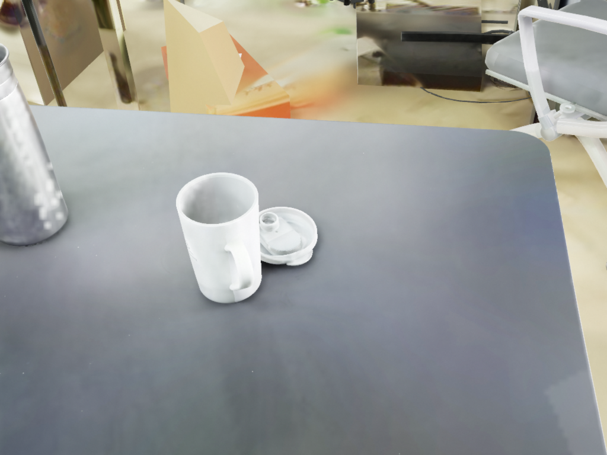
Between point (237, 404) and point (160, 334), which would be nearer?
point (237, 404)

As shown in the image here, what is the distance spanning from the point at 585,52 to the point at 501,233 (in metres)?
1.059

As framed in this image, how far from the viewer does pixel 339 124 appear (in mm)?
1047

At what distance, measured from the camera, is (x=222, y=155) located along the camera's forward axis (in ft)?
3.278

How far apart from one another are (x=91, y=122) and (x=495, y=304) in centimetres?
65.5

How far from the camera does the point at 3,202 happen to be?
2.705 feet

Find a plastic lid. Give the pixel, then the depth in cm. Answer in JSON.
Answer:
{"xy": [288, 247], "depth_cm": 84.1}

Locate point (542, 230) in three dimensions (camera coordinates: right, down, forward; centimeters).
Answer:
(29.1, 0.3, 86.3)

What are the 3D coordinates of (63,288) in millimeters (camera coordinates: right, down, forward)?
(-276, 70, 818)

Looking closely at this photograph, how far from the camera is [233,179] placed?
2.498 feet

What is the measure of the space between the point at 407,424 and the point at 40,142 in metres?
0.519

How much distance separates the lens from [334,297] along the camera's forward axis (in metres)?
0.794

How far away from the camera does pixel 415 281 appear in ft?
2.647

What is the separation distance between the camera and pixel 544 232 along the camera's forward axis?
2.821 ft

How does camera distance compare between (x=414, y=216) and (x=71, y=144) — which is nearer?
(x=414, y=216)

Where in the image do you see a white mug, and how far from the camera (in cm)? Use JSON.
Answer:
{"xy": [213, 234], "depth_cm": 70.9}

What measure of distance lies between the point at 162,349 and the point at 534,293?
41.0cm

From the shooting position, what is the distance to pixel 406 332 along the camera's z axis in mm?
753

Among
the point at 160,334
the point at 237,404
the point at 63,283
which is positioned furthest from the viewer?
the point at 63,283
